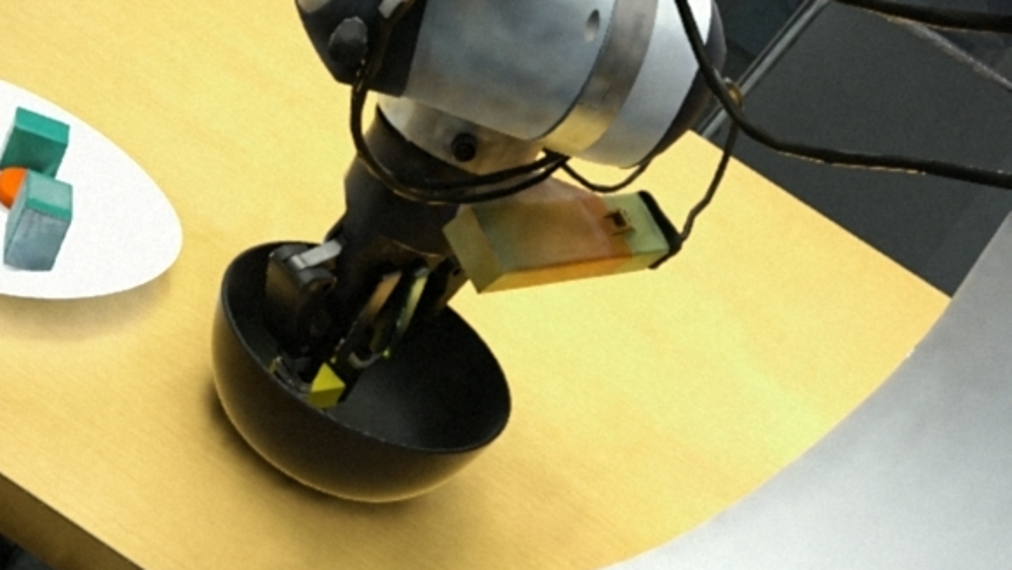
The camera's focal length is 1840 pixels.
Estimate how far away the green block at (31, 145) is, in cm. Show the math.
Real size ~ 3.5 cm
Edges: (5, 136), (64, 157)
Size in the image = sqrt((64 - 5)**2 + (157 - 136)**2) = 63 px
Distance from the camera = focal length * real size / size in the image = 1840 * 3.5 / 63 = 102.2 cm
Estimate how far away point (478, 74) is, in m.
0.743
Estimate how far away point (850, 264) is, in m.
1.579
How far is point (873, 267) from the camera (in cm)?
159.8
